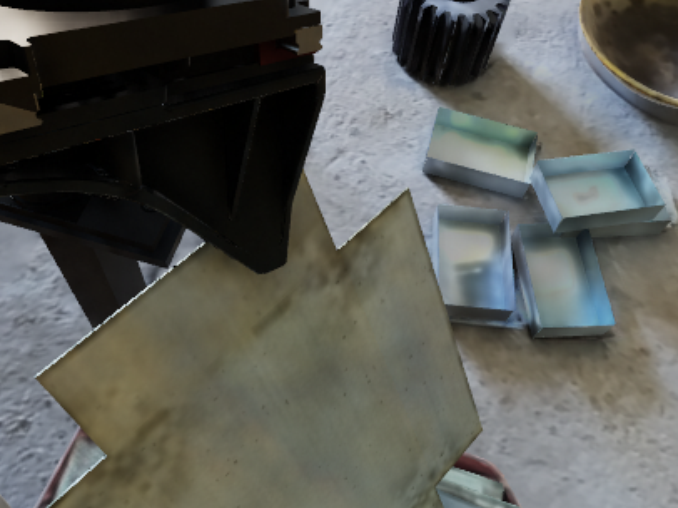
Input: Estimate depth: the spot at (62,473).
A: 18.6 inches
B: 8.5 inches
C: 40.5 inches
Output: A
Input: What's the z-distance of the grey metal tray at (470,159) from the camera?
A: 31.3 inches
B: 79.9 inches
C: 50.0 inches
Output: C
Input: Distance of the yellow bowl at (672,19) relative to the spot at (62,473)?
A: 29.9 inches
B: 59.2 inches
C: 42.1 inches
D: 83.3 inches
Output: B
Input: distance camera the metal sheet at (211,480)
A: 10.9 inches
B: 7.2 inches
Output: A
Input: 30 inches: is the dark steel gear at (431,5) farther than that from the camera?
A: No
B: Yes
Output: B
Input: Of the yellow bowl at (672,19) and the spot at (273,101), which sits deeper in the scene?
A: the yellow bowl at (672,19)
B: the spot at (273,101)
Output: A
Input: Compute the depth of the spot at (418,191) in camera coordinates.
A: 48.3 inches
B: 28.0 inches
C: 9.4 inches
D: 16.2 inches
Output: A
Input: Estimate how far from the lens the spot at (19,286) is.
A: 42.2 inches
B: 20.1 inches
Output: A
